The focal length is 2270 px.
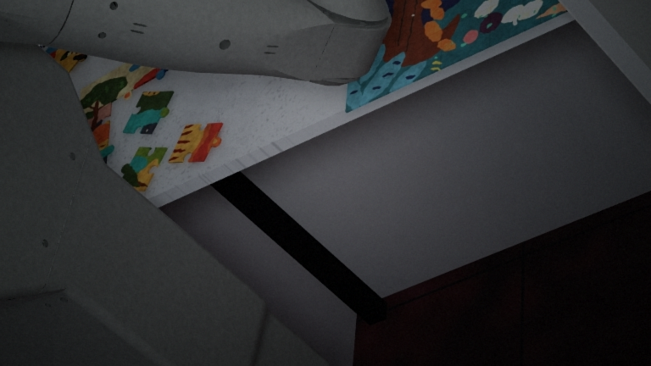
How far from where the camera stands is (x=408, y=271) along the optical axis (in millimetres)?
3355

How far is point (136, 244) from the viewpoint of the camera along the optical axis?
2.268m

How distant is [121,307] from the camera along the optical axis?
2.228 metres

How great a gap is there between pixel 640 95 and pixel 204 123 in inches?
28.39

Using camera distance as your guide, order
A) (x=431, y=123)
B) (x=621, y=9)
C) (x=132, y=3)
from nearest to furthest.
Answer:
(x=132, y=3), (x=621, y=9), (x=431, y=123)

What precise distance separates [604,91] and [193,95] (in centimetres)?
66.4

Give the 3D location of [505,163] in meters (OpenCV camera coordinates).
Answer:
(0.251, -0.027, 3.158)

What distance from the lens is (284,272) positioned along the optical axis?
3.298 meters

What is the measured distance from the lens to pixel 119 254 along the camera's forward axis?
88.35 inches

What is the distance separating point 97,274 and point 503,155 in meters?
1.053

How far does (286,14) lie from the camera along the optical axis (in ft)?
6.721

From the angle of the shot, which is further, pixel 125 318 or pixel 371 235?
pixel 371 235

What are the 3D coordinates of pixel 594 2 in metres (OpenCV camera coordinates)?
(0.253, -0.169, 2.133)

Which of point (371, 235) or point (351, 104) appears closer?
point (351, 104)

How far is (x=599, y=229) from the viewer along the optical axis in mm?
3198

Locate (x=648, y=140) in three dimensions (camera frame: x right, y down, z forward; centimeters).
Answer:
(44.0, -5.8, 310.0)

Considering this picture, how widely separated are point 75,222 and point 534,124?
1040 millimetres

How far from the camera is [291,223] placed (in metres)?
3.250

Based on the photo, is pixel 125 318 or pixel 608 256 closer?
pixel 125 318

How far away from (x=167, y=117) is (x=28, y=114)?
18.10 inches

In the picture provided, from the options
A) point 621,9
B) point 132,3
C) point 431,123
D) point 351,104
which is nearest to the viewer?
point 132,3

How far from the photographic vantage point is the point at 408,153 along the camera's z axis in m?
3.156

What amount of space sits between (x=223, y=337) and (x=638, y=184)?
1004 mm
